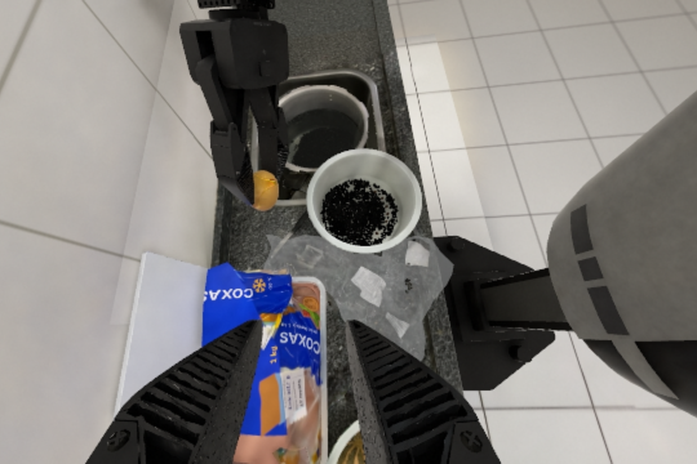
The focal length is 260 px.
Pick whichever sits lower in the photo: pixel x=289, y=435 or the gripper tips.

In the photo, pixel x=289, y=435 appears lower than the gripper tips.

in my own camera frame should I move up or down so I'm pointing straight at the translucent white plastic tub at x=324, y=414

Down.

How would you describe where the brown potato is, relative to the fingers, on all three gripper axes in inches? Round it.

Left by 2 inches, up by 1 inch and forward by 8 inches.

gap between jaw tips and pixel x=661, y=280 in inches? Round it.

About 11 inches.

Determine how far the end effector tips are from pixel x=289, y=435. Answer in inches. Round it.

About 17 inches.

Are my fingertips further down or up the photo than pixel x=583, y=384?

The fingertips are further up in the photo.

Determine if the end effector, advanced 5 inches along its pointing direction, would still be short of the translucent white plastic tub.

Yes.

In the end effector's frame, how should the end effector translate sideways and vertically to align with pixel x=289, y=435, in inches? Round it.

To center pixel x=289, y=435 on the tool axis, the gripper moves 1 inch to the left and 16 inches down.

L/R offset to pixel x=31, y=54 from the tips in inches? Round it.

Left by 11 inches.

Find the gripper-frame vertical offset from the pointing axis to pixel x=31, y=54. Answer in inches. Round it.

Up by 6 inches.

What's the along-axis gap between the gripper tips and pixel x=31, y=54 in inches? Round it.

About 9 inches.

